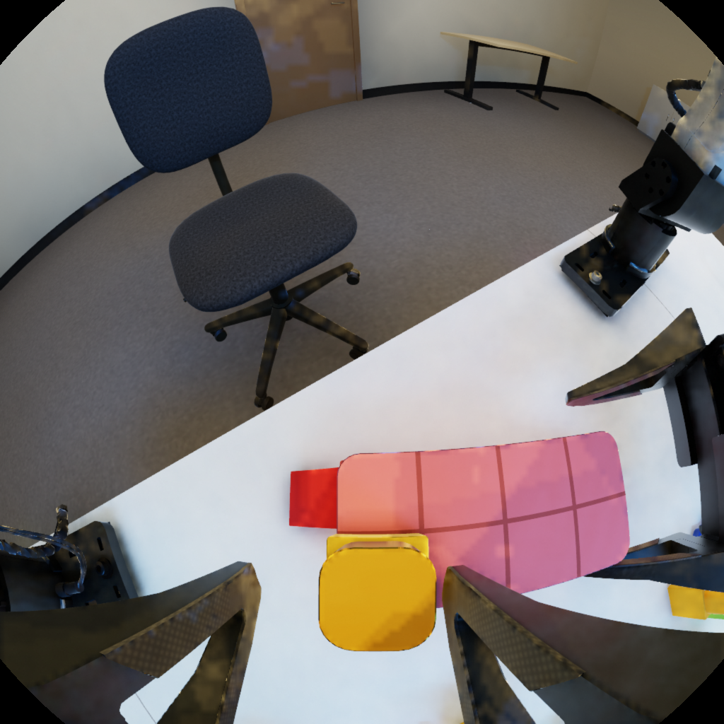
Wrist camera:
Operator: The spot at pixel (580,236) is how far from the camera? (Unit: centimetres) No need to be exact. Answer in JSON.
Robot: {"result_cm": 28}
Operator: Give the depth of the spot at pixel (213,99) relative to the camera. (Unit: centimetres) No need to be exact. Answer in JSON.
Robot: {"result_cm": 57}
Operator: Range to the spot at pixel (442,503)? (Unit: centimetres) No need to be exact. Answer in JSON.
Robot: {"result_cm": 11}
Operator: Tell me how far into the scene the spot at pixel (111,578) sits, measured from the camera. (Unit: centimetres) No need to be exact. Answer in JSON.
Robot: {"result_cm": 13}
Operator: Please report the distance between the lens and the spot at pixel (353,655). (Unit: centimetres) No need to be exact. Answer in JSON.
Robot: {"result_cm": 13}
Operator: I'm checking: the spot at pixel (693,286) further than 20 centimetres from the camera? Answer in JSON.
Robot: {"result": true}
